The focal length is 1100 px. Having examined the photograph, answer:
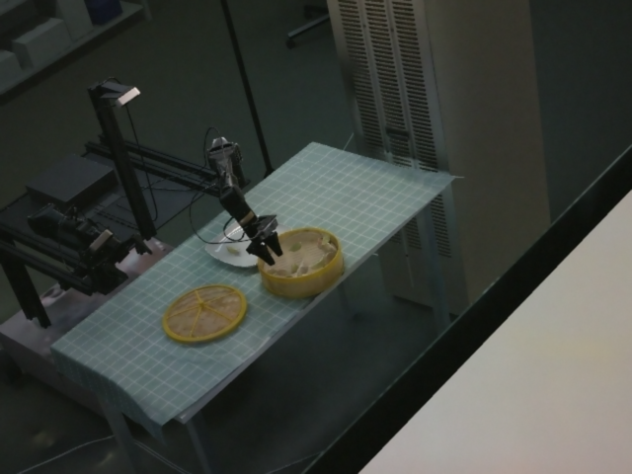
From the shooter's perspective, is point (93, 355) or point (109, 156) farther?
point (109, 156)

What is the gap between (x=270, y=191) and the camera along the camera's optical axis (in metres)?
3.78

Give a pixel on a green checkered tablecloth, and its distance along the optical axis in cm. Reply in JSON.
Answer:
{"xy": [118, 332], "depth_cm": 331.8}

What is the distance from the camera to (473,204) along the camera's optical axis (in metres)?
3.92

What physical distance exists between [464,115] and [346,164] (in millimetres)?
441

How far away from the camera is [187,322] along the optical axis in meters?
3.25

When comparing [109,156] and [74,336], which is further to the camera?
[109,156]

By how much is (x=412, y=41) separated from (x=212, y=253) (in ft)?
3.05

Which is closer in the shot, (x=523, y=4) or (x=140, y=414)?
(x=140, y=414)

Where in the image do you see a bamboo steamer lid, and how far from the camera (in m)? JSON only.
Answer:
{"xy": [197, 317], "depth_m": 3.244}

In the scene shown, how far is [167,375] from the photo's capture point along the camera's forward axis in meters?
3.11

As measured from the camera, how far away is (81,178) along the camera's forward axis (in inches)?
157.83

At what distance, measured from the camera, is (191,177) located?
3945 millimetres

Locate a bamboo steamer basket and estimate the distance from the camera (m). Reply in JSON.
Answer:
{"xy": [283, 286], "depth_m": 3.261}

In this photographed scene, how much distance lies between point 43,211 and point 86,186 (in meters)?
0.41

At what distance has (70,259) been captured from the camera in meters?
3.68

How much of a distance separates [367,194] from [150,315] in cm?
83.1

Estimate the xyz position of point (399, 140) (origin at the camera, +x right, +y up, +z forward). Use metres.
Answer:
(0.290, 0.335, 3.817)

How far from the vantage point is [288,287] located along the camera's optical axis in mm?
3257

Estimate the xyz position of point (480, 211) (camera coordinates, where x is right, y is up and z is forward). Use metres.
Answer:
(0.596, 0.091, 3.974)
